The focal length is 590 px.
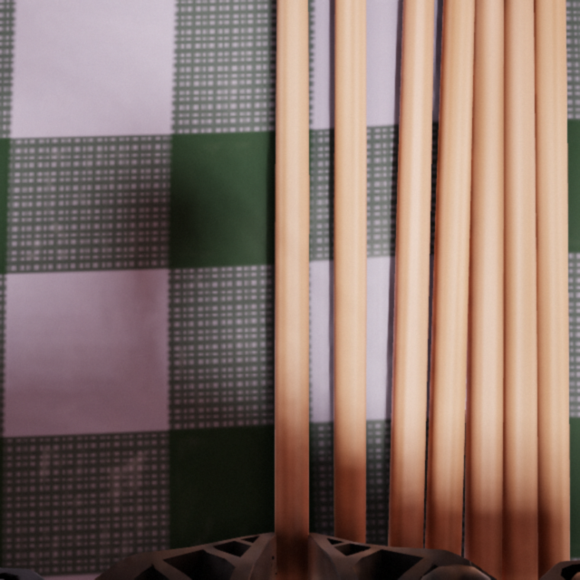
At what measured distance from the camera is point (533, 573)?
0.109 meters

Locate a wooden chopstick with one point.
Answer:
[294, 112]

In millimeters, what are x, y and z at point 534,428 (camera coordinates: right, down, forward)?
(46, 26, 110)

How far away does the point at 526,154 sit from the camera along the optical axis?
0.371 ft

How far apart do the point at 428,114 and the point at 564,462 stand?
70 mm

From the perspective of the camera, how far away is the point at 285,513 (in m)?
0.105

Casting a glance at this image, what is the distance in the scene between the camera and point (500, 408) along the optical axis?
11.1 cm

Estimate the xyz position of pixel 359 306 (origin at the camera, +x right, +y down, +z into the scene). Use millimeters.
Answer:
(13, 3, 112)

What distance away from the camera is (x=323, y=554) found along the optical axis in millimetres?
82

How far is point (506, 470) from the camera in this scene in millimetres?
111

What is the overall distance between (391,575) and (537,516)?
0.146ft

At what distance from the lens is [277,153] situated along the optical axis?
11.0cm

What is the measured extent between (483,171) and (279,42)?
0.150 ft

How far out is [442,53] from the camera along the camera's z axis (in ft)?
0.383
